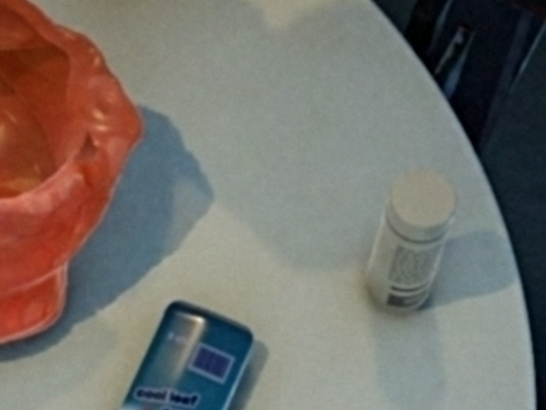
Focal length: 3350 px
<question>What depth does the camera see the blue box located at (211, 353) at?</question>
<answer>2.07 meters</answer>
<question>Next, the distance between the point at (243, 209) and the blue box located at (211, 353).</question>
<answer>0.13 meters</answer>
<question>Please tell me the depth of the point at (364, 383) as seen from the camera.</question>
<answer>2.11 meters</answer>
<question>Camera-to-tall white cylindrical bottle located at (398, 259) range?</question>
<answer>2.08 meters</answer>
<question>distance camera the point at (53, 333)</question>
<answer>2.10 meters</answer>
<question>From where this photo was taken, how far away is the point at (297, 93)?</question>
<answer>2.21 meters</answer>
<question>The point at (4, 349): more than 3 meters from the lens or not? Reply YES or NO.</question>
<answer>NO</answer>
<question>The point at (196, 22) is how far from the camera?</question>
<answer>2.22 meters</answer>
